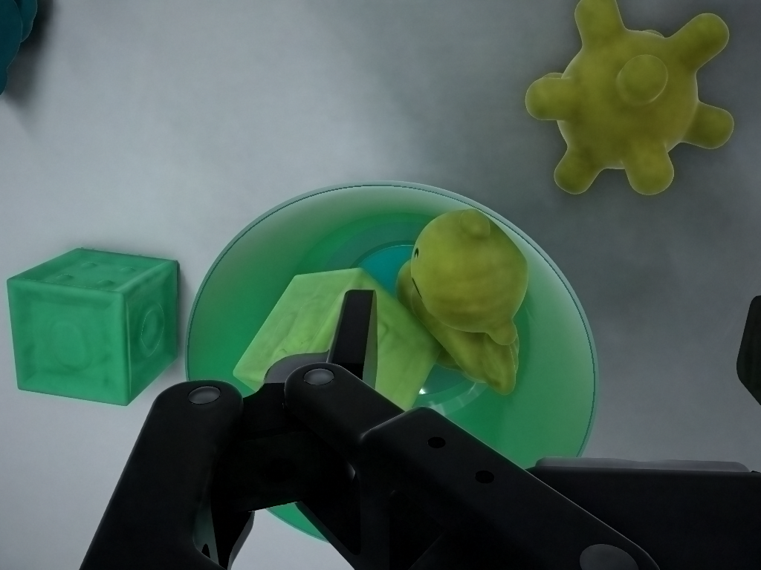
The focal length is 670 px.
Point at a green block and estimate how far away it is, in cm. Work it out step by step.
Pixel: (62, 327)
Endpoints: (11, 328), (177, 325)
Size in pixels = sqrt((177 - 11)^2 + (328 - 325)^2) = 166 px
Actual size ≈ 7.4 cm
Depth = focal length * actual size / size in pixels = 670 * 7.4 / 166 = 29.9 cm
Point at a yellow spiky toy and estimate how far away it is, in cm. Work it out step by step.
Pixel: (633, 118)
Endpoints: (525, 96), (698, 98)
Size in pixels = sqrt((698 - 525)^2 + (98 - 96)^2) = 173 px
Actual size ≈ 6.0 cm
Depth = focal length * actual size / size in pixels = 670 * 6.0 / 173 = 23.2 cm
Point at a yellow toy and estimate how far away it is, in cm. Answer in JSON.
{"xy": [453, 288], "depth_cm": 23.2}
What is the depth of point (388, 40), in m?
0.285
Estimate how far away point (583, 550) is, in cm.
7.2
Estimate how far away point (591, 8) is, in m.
0.235
